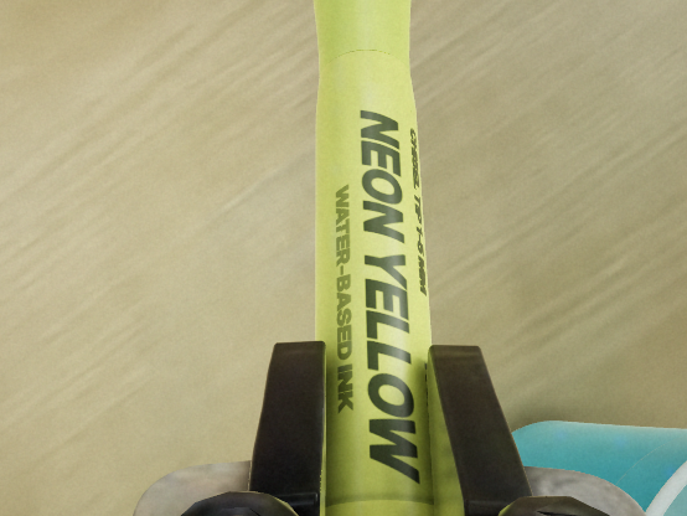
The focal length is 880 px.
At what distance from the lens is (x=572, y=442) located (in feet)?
0.839

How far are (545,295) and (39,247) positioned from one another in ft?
0.555

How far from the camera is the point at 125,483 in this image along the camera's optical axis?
26.8cm

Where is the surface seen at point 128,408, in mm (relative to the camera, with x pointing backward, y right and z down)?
(-269, -66, 46)

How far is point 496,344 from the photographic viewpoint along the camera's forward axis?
30.2 centimetres

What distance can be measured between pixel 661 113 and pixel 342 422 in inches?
9.88

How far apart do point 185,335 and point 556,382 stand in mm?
130

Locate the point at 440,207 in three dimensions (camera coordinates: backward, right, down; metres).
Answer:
(-0.300, 0.033, -0.017)

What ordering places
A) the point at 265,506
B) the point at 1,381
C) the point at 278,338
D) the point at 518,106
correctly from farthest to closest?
the point at 518,106 → the point at 278,338 → the point at 1,381 → the point at 265,506

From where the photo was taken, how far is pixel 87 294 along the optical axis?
0.268 m

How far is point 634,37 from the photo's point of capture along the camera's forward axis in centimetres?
32.3

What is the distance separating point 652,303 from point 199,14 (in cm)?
18.8

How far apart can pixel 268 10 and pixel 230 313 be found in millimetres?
99

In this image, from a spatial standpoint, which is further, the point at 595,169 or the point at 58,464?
the point at 595,169

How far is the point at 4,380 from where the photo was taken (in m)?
0.260

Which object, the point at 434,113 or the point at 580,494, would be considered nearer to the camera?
the point at 580,494

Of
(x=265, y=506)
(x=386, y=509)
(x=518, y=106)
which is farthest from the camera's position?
(x=518, y=106)

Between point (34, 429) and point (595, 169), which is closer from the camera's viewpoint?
point (34, 429)

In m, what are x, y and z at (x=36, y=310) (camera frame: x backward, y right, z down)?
(-0.264, -0.093, 0.016)

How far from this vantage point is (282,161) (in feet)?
0.939

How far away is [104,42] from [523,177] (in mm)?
147

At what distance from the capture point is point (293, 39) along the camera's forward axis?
28.9 centimetres

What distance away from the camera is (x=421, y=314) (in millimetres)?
125
